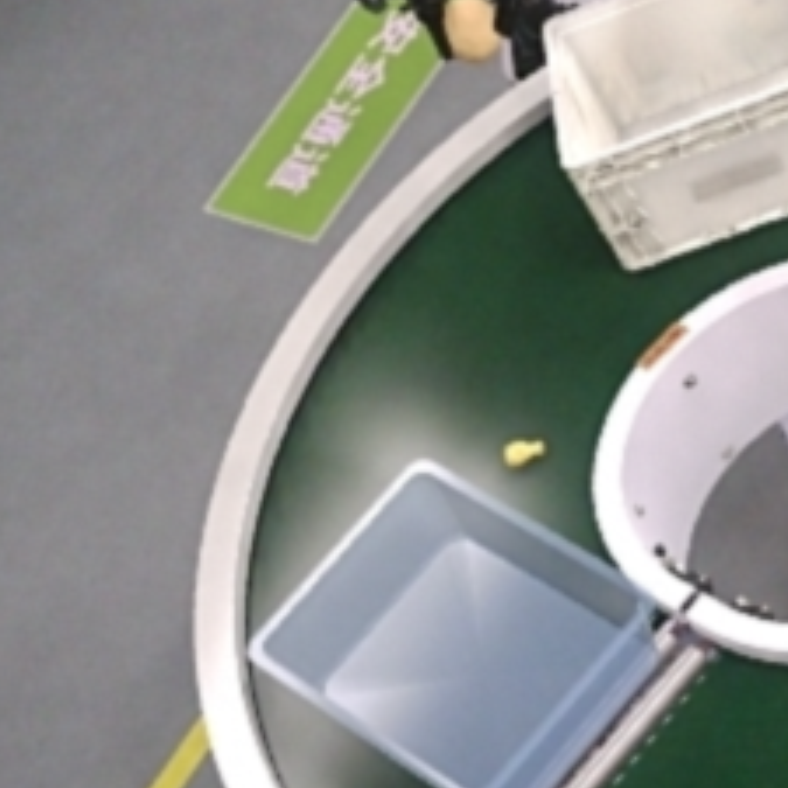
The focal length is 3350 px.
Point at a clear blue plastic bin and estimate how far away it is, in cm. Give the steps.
Position in the image: (464, 653)
Endpoints: (386, 752), (541, 525)
Size in pixels = √((541 - 386)² + (752 - 525)²) = 275 px
Real size ≈ 35.3 cm
Depth = focal length · real size / size in pixels = 3350 · 35.3 / 275 = 430.0 cm
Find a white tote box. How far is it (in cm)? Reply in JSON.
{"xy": [660, 96], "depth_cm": 472.6}
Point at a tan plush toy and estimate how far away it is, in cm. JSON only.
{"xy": [464, 15], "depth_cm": 458.9}
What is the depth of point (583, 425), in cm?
447.0
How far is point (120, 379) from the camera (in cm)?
609.7
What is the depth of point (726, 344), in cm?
447.7
